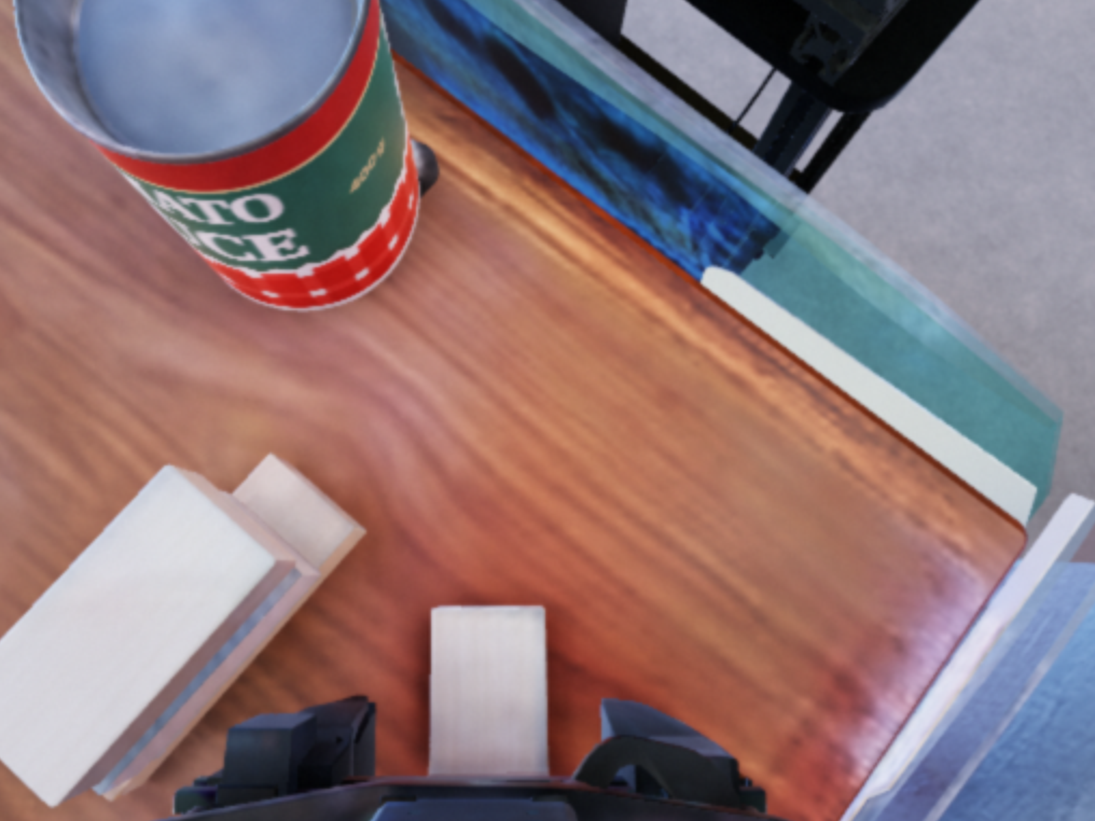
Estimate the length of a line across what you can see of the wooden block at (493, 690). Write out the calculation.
Actual size: about 3.0 cm
Endpoints: (431, 690), (547, 690)
Apparent size = 547 - 431 = 116 px
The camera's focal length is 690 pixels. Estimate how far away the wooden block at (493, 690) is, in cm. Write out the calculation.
Distance from the camera = focal length * actual size / apparent size = 690 * 3.0 / 116 = 17.8 cm
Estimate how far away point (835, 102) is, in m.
0.26
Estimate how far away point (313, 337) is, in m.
0.20
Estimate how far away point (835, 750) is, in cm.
18.7
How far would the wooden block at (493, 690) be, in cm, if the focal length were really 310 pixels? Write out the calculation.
Distance from the camera = focal length * actual size / apparent size = 310 * 3.0 / 116 = 8.0 cm
